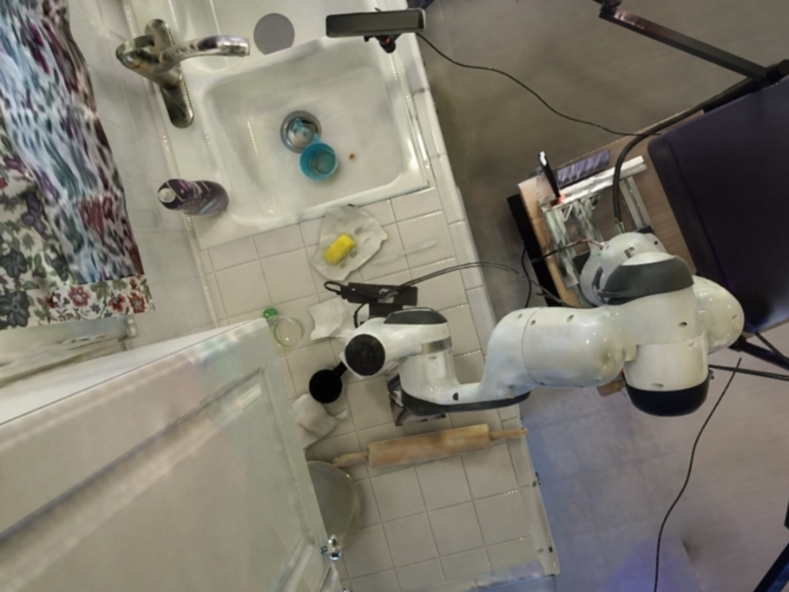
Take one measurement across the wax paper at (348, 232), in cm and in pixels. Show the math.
Physical size ≈ 17.4 cm
Endpoints: (314, 267), (367, 214)
Size in pixels = √((367 − 314)² + (267 − 214)²) = 75 px
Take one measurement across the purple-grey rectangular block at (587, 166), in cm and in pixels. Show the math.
Physical size ≈ 13.7 cm
Endpoints: (558, 179), (610, 157)
Size in pixels = √((610 − 558)² + (179 − 157)²) = 56 px
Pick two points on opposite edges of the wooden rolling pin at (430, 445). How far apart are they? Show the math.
Physical size ≈ 45.0 cm
Endpoints: (333, 461), (528, 430)
Size in pixels = √((528 − 333)² + (461 − 430)²) = 197 px
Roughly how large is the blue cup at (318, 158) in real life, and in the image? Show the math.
Physical size ≈ 9.7 cm
Endpoints: (304, 174), (330, 146)
Size in pixels = √((330 − 304)² + (174 − 146)²) = 38 px
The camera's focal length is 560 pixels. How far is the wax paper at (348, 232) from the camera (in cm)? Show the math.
Depth = focal length × physical size / size in pixels = 560 × 17.4 / 75 = 129.9 cm
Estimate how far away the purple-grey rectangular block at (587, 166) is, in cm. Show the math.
Depth = focal length × physical size / size in pixels = 560 × 13.7 / 56 = 137.0 cm
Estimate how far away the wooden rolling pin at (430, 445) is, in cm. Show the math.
Depth = focal length × physical size / size in pixels = 560 × 45.0 / 197 = 127.9 cm
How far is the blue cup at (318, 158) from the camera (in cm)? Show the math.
Depth = focal length × physical size / size in pixels = 560 × 9.7 / 38 = 142.9 cm
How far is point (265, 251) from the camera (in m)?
1.31
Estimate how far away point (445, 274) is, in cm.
129.3
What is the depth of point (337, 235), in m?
1.30
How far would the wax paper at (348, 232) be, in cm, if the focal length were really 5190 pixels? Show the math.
Depth = focal length × physical size / size in pixels = 5190 × 17.4 / 75 = 1204.1 cm
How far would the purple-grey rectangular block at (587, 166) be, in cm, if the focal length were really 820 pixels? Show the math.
Depth = focal length × physical size / size in pixels = 820 × 13.7 / 56 = 200.6 cm
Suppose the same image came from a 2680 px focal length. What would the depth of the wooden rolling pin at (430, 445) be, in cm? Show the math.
Depth = focal length × physical size / size in pixels = 2680 × 45.0 / 197 = 612.2 cm
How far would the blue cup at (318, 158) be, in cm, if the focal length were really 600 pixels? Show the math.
Depth = focal length × physical size / size in pixels = 600 × 9.7 / 38 = 153.2 cm
